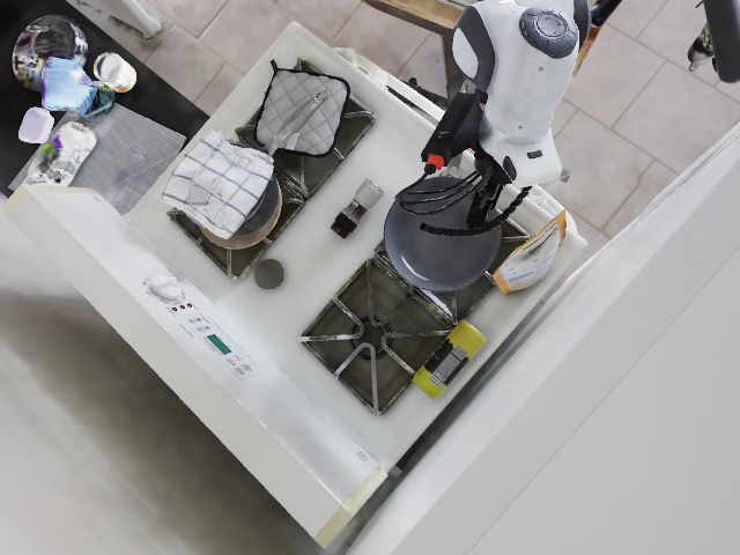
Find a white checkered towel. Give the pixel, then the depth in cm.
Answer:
[217, 165], 97.9 cm

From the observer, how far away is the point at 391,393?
3.425 feet

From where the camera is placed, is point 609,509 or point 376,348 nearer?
point 609,509

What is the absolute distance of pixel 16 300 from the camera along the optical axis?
1077mm

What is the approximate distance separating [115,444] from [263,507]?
314 millimetres

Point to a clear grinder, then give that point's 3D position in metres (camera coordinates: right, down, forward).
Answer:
(369, 197), at (-0.001, -0.152, 1.057)

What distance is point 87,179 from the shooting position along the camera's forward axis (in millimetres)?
1424

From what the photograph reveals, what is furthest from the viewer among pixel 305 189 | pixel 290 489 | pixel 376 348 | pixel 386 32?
pixel 386 32

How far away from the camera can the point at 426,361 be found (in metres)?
1.03

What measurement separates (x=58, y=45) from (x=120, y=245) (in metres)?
0.85

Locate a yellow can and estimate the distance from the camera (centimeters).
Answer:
(466, 342), 97.1 centimeters

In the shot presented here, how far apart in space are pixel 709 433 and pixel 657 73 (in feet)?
6.21

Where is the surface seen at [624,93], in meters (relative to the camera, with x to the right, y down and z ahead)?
(0.877, -0.634, 1.927)

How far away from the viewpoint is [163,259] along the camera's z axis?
1008 millimetres

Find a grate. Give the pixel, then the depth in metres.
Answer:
(230, 275), 1.104 metres

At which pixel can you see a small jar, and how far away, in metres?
(116, 71), 1.460 metres

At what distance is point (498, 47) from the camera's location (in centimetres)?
66.1

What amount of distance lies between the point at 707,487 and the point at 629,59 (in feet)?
6.32

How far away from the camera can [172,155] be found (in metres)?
1.39

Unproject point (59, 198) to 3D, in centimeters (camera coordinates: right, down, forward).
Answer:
(-53.7, -13.7, 96.9)

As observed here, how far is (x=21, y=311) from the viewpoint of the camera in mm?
1052

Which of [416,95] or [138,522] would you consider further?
[416,95]
